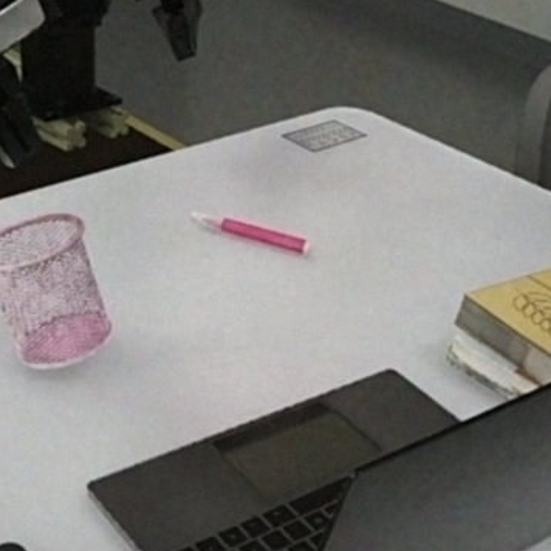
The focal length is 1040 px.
Quick one: depth of the pink pen holder at <70, 341>, in millimetres? Number only.
849
Quick one: depth of the surface at <542, 175>, in millimetres? Number only.
1621
Quick one: depth of the surface at <98, 333>, in millimetres? Number only.
851
Quick one: depth of the surface at <45, 84>, in millimetres? Number only.
1307
